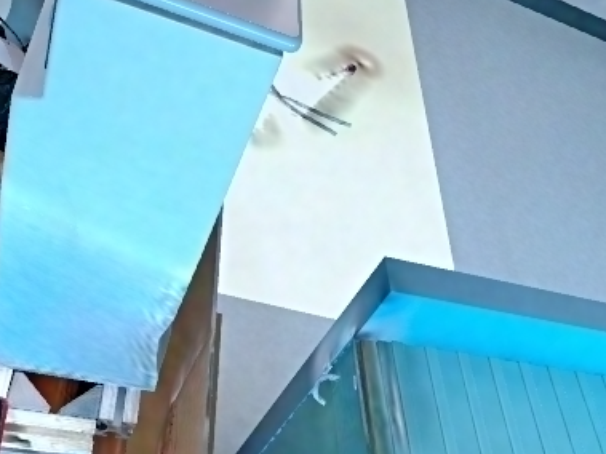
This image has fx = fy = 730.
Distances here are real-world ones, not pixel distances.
Input: Straight-line distance, the spot at 87,234 to the spot at 151,406?
Output: 42.1 cm
Input: What's the length of the vector from the spot at 123,51 to the washing machine @ 127,130?
Output: 6.1 cm
Input: Where along the depth axis is the spot at 87,234, counting from the camera?
Output: 56.8 cm
Input: what is distance of the washing machine @ 127,130 to the camera
Output: 49.2 cm
Input: How distant is the spot at 34,56 from the spot at 63,146?
Output: 6.1 cm
Input: Measure the spot at 152,438 to the spot at 138,128, straight line.
Output: 48.6 cm
Input: Less than 31 cm between the lens and the spot at 123,51? True or false?
Output: false
Input: Tell me the distance from the camera to the spot at 63,146.
Output: 50.2 cm
